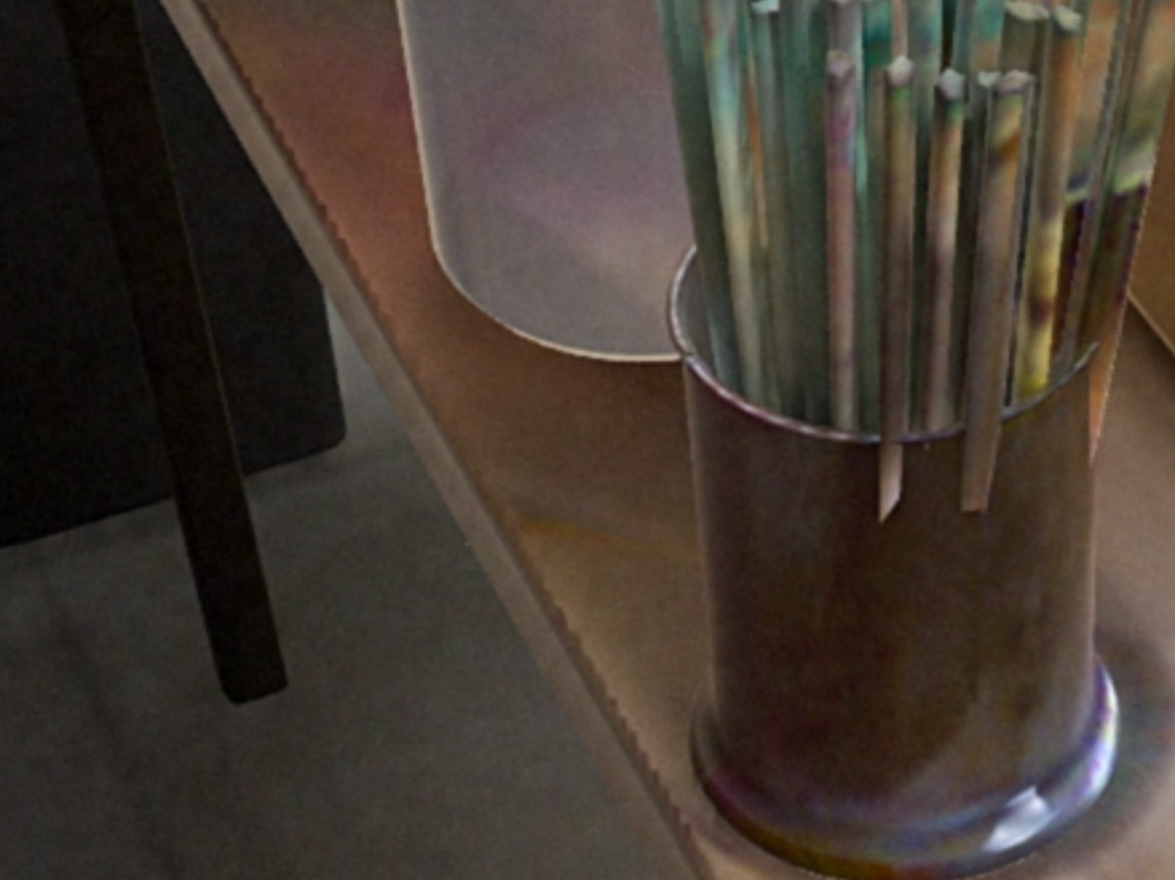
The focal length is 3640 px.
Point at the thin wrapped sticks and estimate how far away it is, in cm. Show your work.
Location: (967, 215)
Opposite edges: (680, 147), (1174, 66)
Apparent size = √((1174 - 680)² + (147 - 66)²) = 501 px
Actual size ≈ 10.0 cm
Depth = focal length · actual size / apparent size = 3640 · 10.0 / 501 = 72.7 cm
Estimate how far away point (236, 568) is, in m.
1.837
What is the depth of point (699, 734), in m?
0.820
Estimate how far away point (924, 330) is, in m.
0.694
